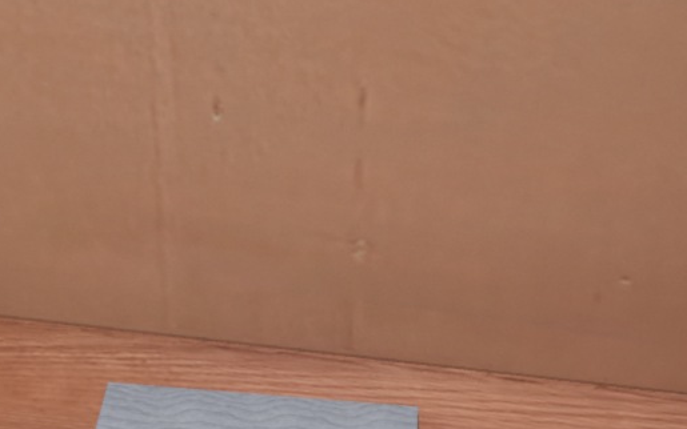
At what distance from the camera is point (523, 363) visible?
1112 millimetres

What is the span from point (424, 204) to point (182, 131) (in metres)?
0.18

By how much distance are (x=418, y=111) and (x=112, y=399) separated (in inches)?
11.28

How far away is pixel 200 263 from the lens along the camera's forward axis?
108.8 centimetres

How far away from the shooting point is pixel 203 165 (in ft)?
3.37

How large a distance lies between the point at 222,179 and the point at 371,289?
14.5cm

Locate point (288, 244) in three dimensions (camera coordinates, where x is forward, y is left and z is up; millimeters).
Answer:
(1064, 41, -22)

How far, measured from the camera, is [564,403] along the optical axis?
110.0 cm

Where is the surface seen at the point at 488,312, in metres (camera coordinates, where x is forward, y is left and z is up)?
(1.083, -0.108, -0.073)

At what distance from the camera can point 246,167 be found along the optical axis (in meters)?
1.02

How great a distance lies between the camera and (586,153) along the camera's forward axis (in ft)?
3.20

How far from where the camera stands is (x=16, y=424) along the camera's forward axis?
107.0cm

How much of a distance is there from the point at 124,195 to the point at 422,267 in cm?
22.6

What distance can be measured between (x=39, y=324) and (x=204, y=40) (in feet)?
1.06

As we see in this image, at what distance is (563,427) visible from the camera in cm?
108.2

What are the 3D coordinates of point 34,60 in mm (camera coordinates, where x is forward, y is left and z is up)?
(983, 216, 107)

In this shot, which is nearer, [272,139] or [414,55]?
[414,55]

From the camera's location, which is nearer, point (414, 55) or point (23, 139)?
point (414, 55)

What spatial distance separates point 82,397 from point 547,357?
1.166 ft

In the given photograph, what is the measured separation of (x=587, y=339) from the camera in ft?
3.57

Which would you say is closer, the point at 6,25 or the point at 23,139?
the point at 6,25
